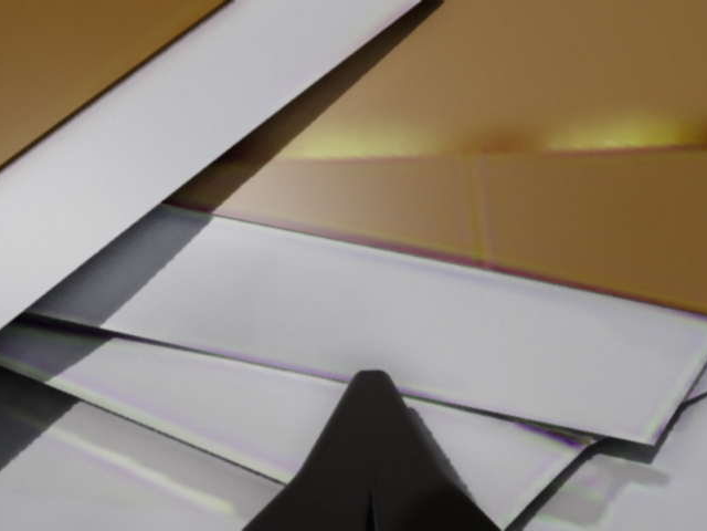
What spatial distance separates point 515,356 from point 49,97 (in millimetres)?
83

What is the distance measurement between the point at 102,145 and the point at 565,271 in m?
0.07

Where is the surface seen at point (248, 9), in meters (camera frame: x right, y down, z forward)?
(-0.017, -0.042, 0.131)

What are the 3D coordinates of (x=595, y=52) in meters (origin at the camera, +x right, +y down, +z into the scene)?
(0.041, -0.036, 0.136)

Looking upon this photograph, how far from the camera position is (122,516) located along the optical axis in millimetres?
137

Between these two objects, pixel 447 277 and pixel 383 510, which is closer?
pixel 383 510

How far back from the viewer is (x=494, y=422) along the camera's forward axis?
13.0 centimetres

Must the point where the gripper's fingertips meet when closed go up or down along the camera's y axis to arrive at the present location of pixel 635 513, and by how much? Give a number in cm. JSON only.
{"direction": "down", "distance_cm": 2.1}

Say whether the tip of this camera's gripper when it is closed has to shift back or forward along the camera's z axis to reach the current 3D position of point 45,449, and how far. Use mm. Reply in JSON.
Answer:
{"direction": "forward", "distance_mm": 21}

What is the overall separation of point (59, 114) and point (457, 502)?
0.09 meters

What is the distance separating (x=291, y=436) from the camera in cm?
12.9

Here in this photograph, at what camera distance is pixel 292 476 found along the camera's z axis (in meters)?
0.12

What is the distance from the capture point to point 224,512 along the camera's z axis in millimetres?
136

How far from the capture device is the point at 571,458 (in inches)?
5.03

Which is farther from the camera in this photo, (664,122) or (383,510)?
(664,122)

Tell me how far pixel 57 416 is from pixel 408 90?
0.270 feet

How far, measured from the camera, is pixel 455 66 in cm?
13.7

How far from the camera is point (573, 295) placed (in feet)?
0.42

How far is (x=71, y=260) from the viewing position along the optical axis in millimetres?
120

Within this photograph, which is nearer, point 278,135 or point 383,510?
point 383,510

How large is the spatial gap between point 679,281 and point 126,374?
9.1cm

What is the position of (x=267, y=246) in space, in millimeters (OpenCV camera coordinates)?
(-14, -3, 133)

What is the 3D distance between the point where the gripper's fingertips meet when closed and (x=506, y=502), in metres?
0.03

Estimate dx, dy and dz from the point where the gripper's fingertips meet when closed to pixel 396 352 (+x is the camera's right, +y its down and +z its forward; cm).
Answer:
(0.4, -0.6, 1.1)
